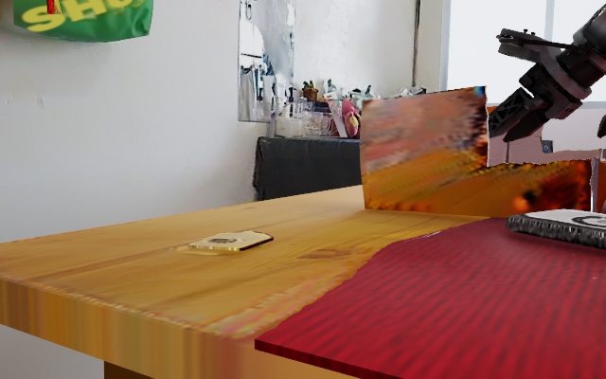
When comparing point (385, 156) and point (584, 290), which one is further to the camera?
point (385, 156)

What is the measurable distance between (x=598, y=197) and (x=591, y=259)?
0.508ft

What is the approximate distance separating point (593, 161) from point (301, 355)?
65.1 cm

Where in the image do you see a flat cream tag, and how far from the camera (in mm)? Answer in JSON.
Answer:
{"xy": [240, 240], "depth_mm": 369}

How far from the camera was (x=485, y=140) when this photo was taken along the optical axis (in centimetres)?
49.6

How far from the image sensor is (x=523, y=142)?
0.743 metres

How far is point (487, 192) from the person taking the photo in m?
0.498

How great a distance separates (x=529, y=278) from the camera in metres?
0.284

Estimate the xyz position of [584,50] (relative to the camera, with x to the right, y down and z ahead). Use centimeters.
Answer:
(28.7, -14.1, 53.8)

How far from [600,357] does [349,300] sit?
10.0cm

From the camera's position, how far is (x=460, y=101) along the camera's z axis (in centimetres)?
50.6

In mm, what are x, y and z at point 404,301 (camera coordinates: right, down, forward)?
(46, 51, 240)

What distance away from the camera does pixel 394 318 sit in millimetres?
218

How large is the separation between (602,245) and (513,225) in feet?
0.214

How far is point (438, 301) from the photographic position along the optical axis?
24.1 cm

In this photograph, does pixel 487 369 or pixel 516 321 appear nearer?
pixel 487 369

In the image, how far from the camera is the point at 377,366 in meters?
0.173
